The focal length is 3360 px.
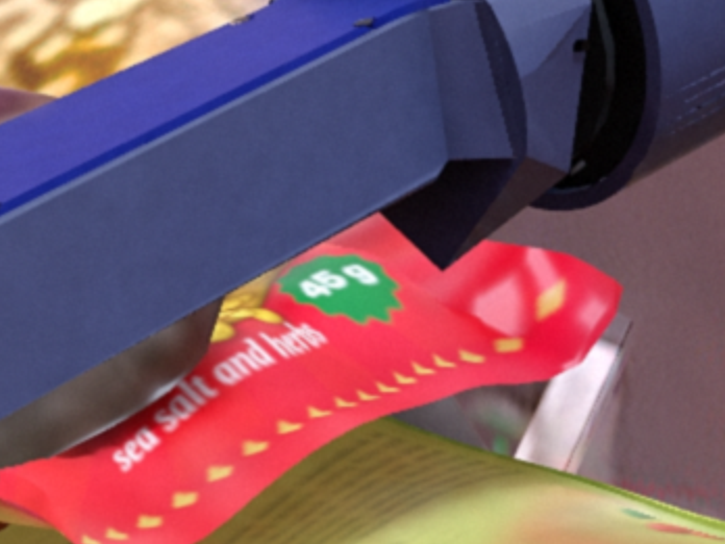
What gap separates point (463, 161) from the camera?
20.04 inches

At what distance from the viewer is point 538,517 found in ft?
2.319

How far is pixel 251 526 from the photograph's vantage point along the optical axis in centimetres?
73.7

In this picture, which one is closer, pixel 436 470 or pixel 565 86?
pixel 565 86

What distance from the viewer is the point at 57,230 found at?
1.477 ft

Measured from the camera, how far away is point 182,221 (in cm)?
46.5

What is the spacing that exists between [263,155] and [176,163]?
0.053ft

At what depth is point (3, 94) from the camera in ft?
2.553

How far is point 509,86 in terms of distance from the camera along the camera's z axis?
0.495 meters

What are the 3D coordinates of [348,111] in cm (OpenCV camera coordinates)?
(-0.2, -2.3, 48.6)

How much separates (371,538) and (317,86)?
0.799 feet

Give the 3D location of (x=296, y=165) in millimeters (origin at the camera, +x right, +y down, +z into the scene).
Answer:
(-9, -15, 480)

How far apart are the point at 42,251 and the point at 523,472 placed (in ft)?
1.051

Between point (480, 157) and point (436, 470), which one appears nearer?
point (480, 157)

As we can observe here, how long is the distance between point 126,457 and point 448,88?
8.46 inches

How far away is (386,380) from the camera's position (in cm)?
71.2

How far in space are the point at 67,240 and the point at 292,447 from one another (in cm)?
24.1

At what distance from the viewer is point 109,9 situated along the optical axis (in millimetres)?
824

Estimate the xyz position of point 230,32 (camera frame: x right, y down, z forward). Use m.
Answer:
(-0.020, -0.036, 0.505)

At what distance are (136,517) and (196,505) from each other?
1.3 centimetres
